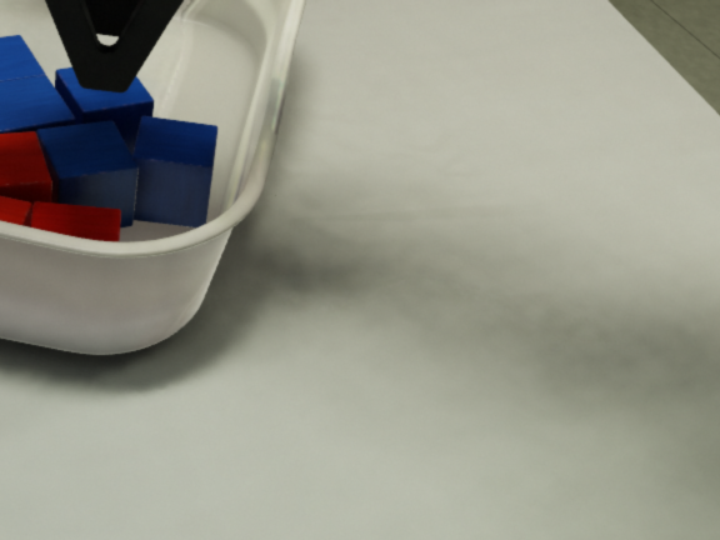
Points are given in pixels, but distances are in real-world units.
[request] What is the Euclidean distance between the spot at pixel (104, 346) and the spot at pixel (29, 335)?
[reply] 2.6 centimetres
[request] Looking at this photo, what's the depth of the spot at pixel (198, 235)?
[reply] 37.2 centimetres
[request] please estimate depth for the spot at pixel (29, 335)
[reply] 40.1 centimetres
